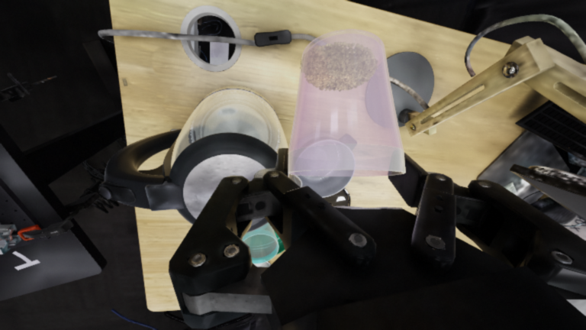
finger alignment to the desk lamp located at [561, 91] (millimetres; use signs: + is right and up)	(+213, +37)
the lamp cord located at [275, 38] offset above or below gripper aim (wrist camera) (millimetres; positive means up)	+87
the lamp cord located at [275, 38] left-right offset from the fingertips (millimetres; count right as positive)	-62
